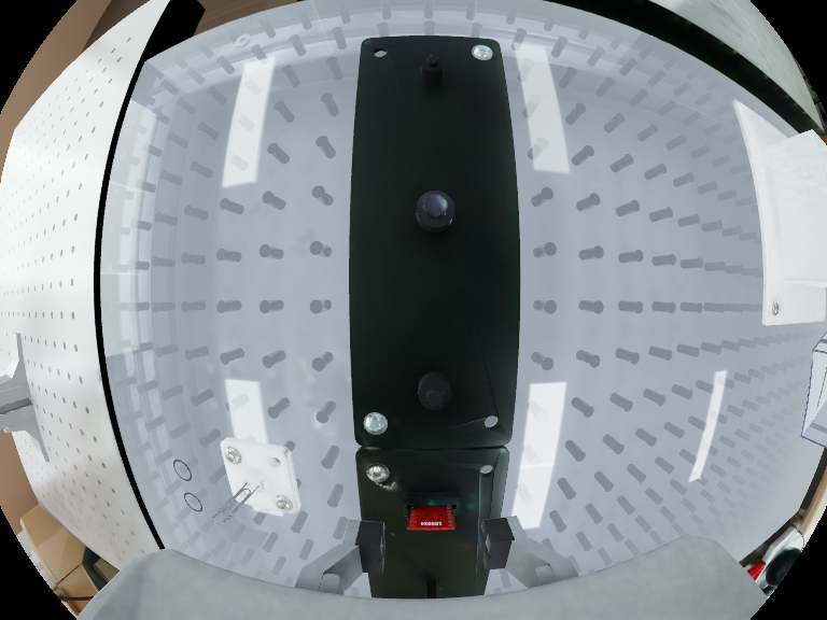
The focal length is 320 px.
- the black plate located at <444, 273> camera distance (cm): 12
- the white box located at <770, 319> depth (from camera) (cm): 12
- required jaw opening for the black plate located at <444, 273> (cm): 7
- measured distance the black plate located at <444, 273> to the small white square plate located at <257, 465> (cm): 13
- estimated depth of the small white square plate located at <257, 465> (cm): 13
